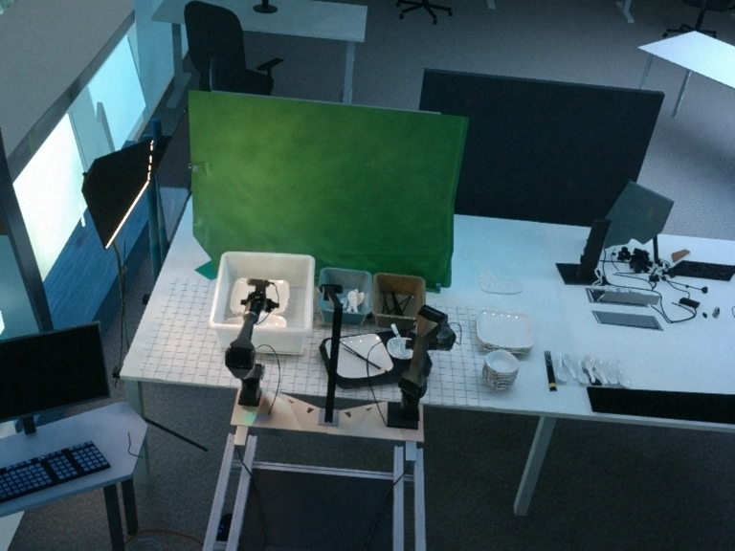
3D dist the flat black slab at (709, 404) to the dish at (499, 363) - 2.8 feet
Euclidean the brown bin at (383, 281)–the keyboard at (54, 474) - 5.1 feet
the flat black slab at (709, 404) depth from viewpoint - 10.8 feet
the keyboard at (54, 474) depth - 9.6 feet
distance between the plate at (487, 319) and the monitor stand at (569, 275) - 2.0 feet
the monitor stand at (569, 275) depth (from camera) - 12.9 feet
